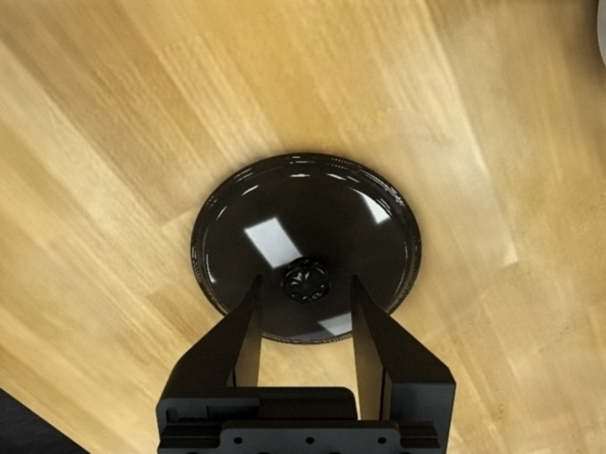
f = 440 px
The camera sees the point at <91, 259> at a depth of twenty-four centimetres.
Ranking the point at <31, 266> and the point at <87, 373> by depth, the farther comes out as the point at <87, 373>.
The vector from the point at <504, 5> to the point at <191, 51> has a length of thirteen centimetres.
